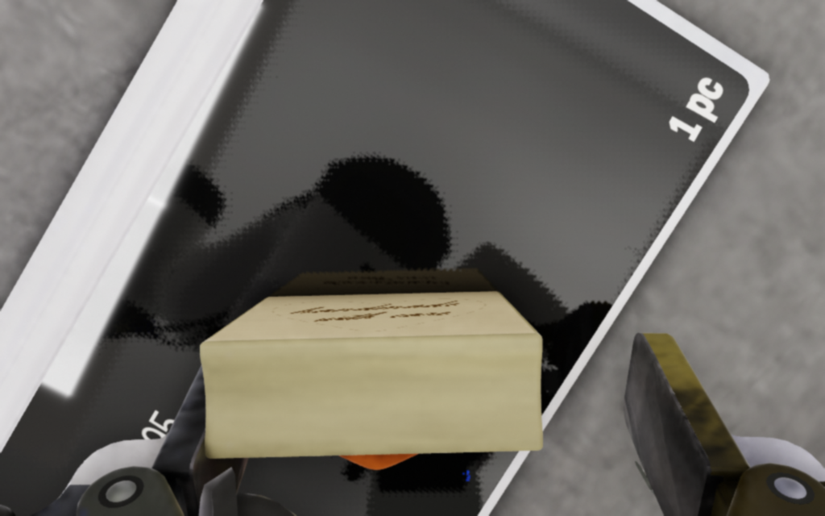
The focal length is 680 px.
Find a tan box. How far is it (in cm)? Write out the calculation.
Position in the image: (389, 367)
Edges: (204, 386), (540, 378)
Size in pixels = sqrt((540 - 204)**2 + (386 - 378)**2) = 336 px
Actual size ~ 5.2 cm
Depth = focal length * actual size / size in pixels = 680 * 5.2 / 336 = 10.5 cm
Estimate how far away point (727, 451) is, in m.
0.102
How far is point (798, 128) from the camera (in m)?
0.166
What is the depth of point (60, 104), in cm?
16.4
